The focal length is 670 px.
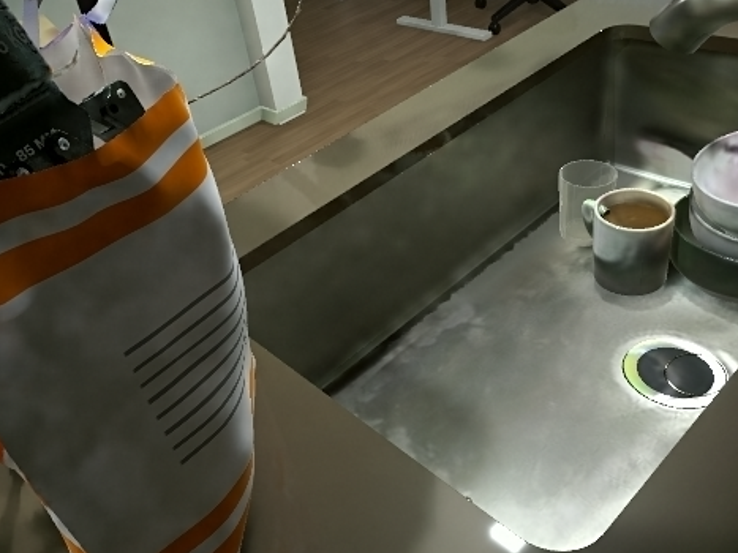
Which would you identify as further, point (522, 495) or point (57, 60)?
point (522, 495)

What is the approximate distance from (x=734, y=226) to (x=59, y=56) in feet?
2.293

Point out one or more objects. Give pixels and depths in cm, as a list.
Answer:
- mug [621, 236]: 80.4 cm

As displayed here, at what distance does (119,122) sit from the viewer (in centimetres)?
33.4

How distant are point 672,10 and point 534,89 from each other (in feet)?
1.180

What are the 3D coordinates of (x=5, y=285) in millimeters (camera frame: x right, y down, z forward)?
(-134, 3, 239)

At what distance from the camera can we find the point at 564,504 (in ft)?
2.113

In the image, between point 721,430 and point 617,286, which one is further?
point 617,286

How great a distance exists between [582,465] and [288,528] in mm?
371

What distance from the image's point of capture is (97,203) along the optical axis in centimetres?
25.4

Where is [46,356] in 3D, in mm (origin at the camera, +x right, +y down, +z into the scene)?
(-127, 32, 258)

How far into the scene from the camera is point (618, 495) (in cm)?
64.6

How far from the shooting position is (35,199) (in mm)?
242

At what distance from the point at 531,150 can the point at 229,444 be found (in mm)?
709

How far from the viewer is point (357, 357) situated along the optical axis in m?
0.822

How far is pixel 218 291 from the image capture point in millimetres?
326

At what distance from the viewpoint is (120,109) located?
335 mm

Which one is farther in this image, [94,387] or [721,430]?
[721,430]
